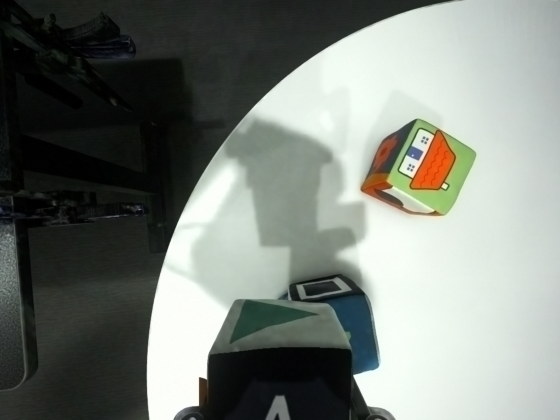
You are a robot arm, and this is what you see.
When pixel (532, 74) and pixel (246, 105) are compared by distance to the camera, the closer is pixel (532, 74).
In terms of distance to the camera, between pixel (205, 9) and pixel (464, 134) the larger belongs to pixel (205, 9).
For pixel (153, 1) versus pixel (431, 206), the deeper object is pixel (153, 1).
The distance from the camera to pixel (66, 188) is one hundred five centimetres.
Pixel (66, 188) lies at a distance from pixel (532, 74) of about one hundred thirty-eight centimetres.
